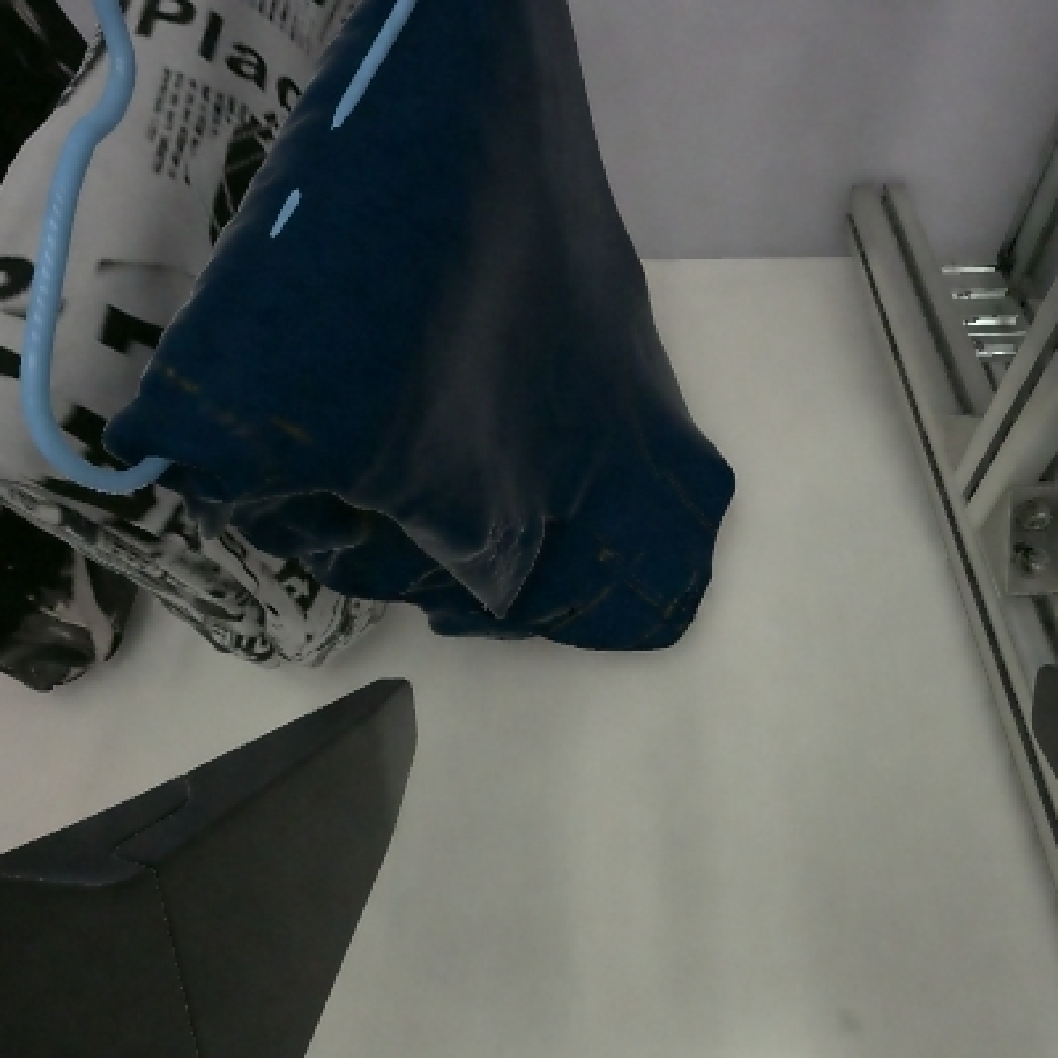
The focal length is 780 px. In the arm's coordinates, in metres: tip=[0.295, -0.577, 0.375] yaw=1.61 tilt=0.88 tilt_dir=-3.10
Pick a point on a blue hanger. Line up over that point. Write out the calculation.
Blue hanger: at (62, 234)
Spot straight below the gripper: (673, 949)
Error right in the image ≈ -0.102 m
Error up in the image ≈ 0.069 m
Image right, in the arm's axes = (cos(yaw), sin(yaw)) = (cos(1.61), sin(1.61)) = (-0.039, 0.999)
Image up, in the arm's axes = (-sin(yaw), cos(yaw)) = (-0.999, -0.039)
Move = error right × image right + error up × image up = -0.102 × (-0.039, 0.999) + 0.069 × (-0.999, -0.039) = (-0.065, -0.105) m
Goal = tip + move = (0.295, -0.577) + (-0.065, -0.105) = (0.230, -0.682) m
Length of the move = √((-0.065)² + (-0.105)²) = 0.123 m
Lined up already (within 0.02 m)? 0.123 ≥ 0.02, so no
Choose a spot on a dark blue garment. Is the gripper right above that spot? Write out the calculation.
Dark blue garment: at (551, 445)
Spot straight below the gripper: (673, 949)
Error right in the image ≈ -0.048 m
Error up in the image ≈ 0.181 m
Image right, in the arm's axes = (cos(yaw), sin(yaw)) = (cos(1.61), sin(1.61)) = (-0.039, 0.999)
Image up, in the arm's axes = (-sin(yaw), cos(yaw)) = (-0.999, -0.039)
Move = error right × image right + error up × image up = -0.048 × (-0.039, 0.999) + 0.181 × (-0.999, -0.039) = (-0.179, -0.055) m
Goal = tip + move = (0.295, -0.577) + (-0.179, -0.055) = (0.116, -0.632) m
Length of the move = √((-0.179)² + (-0.055)²) = 0.187 m
Lined up (within 0.02 m)? 0.187 ≥ 0.02, so no
